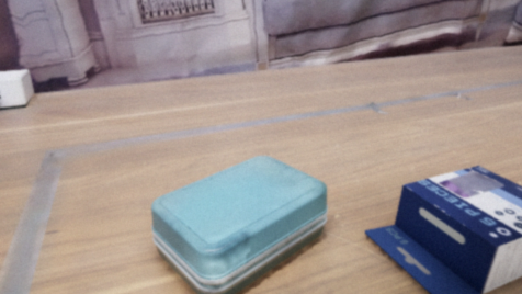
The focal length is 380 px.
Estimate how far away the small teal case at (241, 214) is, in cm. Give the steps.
True size ≈ 12.2 cm
Endpoints: (168, 265), (304, 172)
Size in the image = sqrt((304 - 168)^2 + (265 - 172)^2) = 165 px
Distance = focal length * true size / size in the image = 380 * 12.2 / 165 = 28.1 cm
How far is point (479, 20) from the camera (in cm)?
95.6
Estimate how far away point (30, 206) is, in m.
0.344
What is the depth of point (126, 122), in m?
0.536
